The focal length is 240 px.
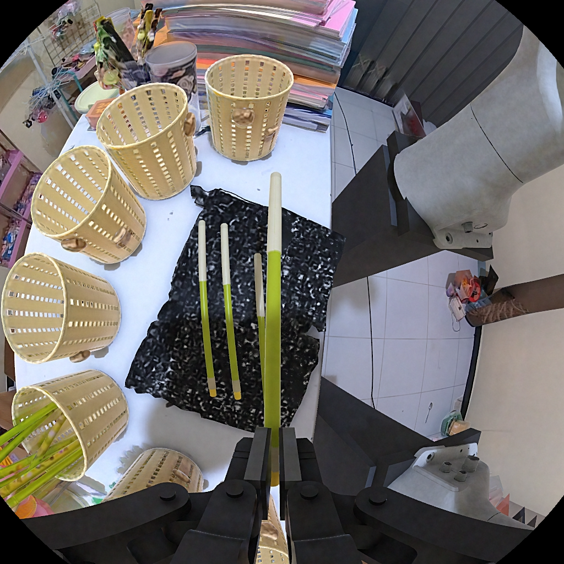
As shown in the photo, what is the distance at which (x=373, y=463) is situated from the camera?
9.69 inches

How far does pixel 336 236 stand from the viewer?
0.27 metres

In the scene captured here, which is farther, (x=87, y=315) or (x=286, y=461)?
(x=87, y=315)

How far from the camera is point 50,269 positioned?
150 mm

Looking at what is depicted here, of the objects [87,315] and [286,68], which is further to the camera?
[286,68]

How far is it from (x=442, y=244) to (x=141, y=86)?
0.39 m

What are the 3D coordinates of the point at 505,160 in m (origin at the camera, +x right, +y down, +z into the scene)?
(0.214, -0.117, 0.141)

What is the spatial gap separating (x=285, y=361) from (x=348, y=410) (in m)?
0.34

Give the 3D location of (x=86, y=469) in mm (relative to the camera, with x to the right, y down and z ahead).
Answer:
(-147, 141, 100)

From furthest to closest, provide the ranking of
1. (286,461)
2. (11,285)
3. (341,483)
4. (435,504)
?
(341,483) > (435,504) > (11,285) > (286,461)

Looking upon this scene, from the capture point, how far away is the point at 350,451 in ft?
0.96

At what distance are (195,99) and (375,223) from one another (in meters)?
0.29

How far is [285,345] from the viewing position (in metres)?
0.24

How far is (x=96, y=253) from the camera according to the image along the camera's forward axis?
173 millimetres

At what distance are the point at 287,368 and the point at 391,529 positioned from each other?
0.671 ft

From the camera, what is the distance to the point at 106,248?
0.18 m

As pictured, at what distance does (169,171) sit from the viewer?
0.20m
